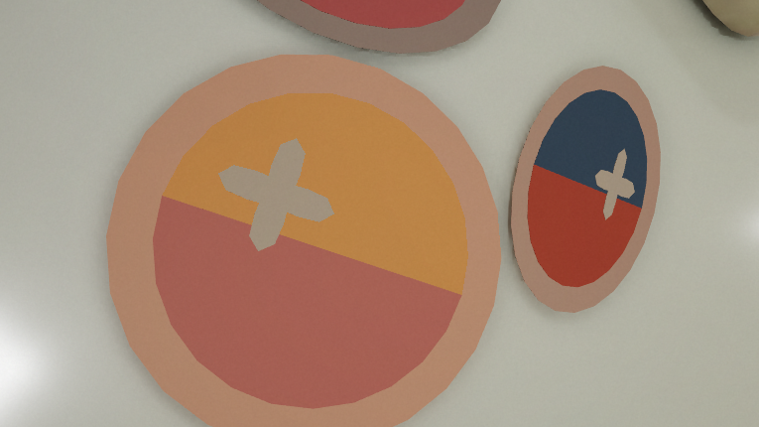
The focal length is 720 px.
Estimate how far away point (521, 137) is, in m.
0.145
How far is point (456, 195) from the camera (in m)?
0.136
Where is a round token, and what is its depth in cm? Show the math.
Location: (307, 263)
Edge pixels: (107, 252), (500, 252)
Size in the image = 500 - 107 = 393 px
Physical size ~ 6.9 cm
Distance = focal length * physical size / size in the image = 720 * 6.9 / 393 = 12.6 cm
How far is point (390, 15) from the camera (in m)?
0.134
